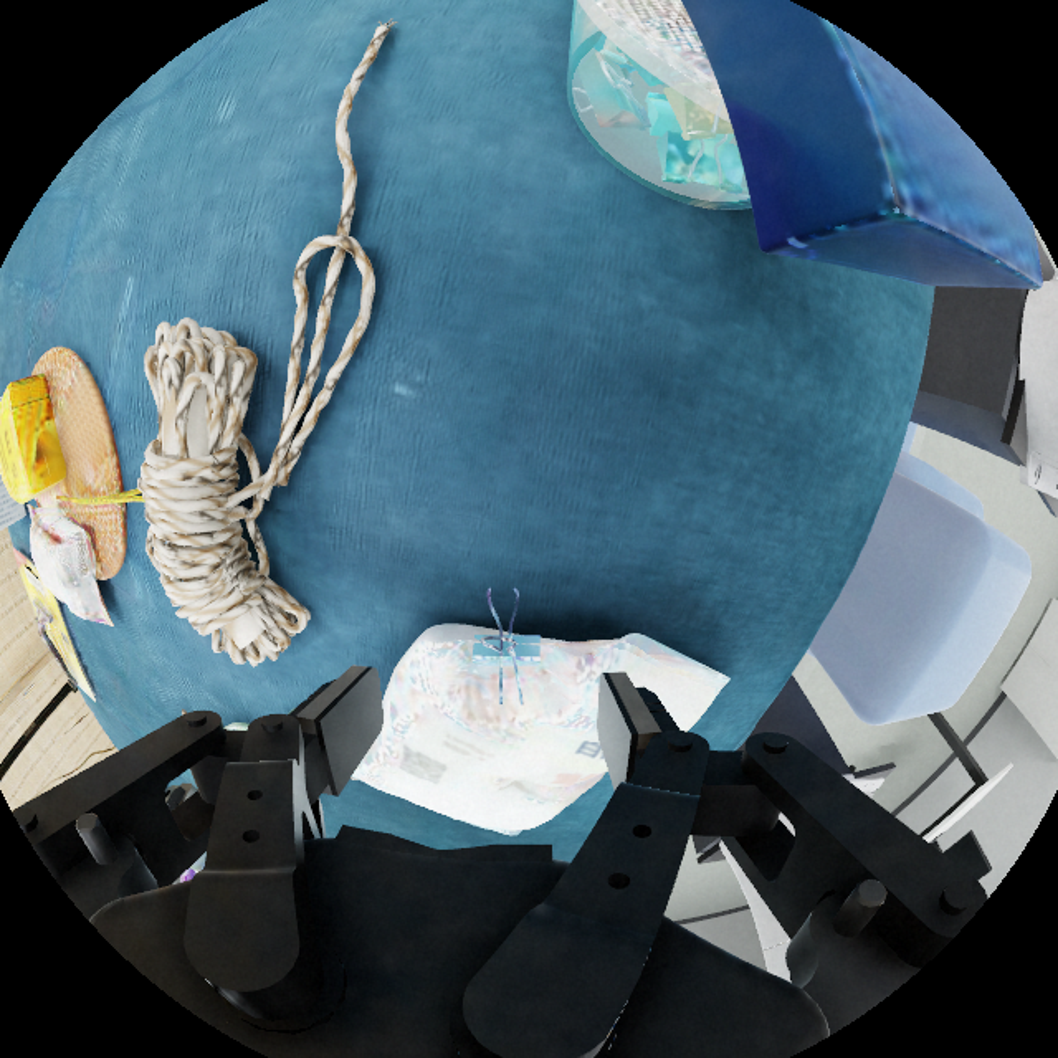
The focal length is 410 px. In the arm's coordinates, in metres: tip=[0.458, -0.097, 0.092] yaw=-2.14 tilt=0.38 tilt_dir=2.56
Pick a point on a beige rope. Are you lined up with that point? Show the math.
Beige rope: at (319, 336)
Where the gripper would land: (493, 639)
Gap right in the image ≈ -0.062 m
Gap up in the image ≈ 0.104 m
Image right, in the arm's axes = (cos(yaw), sin(yaw)) = (cos(-2.14), sin(-2.14)) = (-0.539, -0.842)
Image up, in the arm's axes = (-sin(yaw), cos(yaw)) = (0.842, -0.539)
Move = gap right · image right + gap up · image up = -0.062 · (-0.539, -0.842) + 0.104 · (0.842, -0.539) = (0.121, -0.004) m
New position = tip + move = (0.458, -0.097) + (0.121, -0.004) = (0.579, -0.101) m
Length of the move = √(0.121² + (-0.004)²) = 0.121 m
Lined up (within 0.02 m)? 0.121 ≥ 0.02, so no
